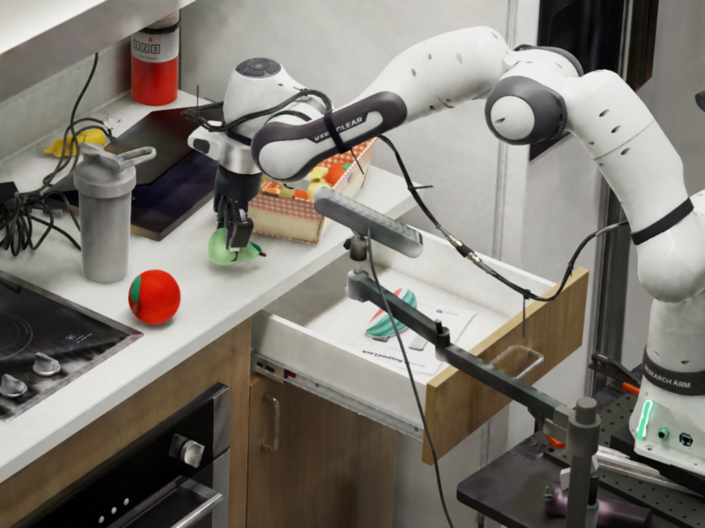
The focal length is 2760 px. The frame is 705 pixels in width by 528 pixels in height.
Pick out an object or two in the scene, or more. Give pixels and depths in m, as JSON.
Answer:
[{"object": "red plush toy", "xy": [161, 302], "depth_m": 4.314}, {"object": "shaker bottle", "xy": [100, 266], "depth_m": 4.441}, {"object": "green pear plush toy", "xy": [218, 240], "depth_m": 4.463}, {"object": "hob knob", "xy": [14, 384], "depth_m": 4.166}]

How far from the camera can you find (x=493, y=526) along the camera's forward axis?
513.0 cm

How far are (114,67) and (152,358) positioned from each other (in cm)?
86.2

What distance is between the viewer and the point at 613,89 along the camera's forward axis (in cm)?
407.1

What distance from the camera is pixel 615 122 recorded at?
4.064 m

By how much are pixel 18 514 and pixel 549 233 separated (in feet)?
3.976

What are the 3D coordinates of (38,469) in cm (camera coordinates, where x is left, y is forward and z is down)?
(47.1, 414.4, 30.8)

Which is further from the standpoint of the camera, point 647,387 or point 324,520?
point 324,520

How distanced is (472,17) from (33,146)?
80.8 centimetres

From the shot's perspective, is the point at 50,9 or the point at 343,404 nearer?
the point at 50,9

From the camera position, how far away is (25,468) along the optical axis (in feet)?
13.499

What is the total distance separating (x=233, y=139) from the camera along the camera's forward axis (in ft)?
14.201

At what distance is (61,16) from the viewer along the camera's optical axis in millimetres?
3854

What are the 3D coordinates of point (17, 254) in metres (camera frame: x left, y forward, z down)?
(0.548, 4.516, -0.015)

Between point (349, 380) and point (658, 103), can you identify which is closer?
point (349, 380)

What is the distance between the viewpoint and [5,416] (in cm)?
412.5

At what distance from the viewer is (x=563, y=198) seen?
4.891 m

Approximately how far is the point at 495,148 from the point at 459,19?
236 millimetres
